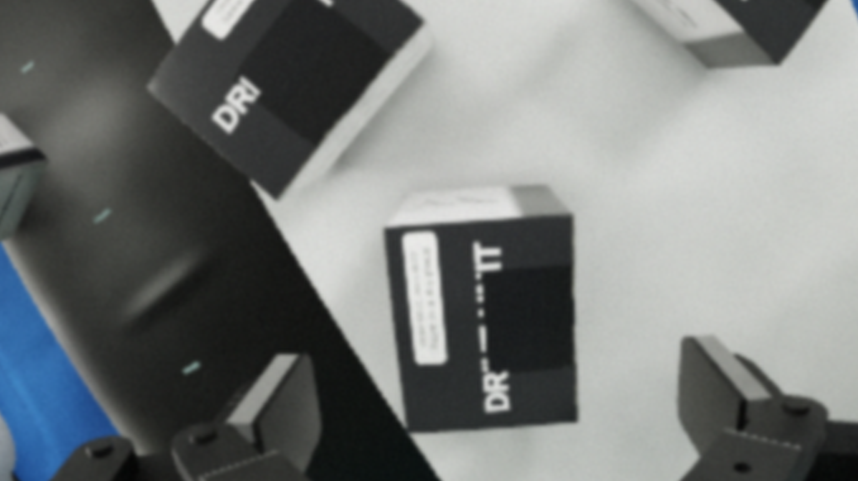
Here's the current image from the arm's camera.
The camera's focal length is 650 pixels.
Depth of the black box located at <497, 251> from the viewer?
About 15.8 cm from the camera.
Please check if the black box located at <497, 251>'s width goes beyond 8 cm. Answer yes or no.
no
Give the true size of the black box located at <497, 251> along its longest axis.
Roughly 7.0 cm at its longest.
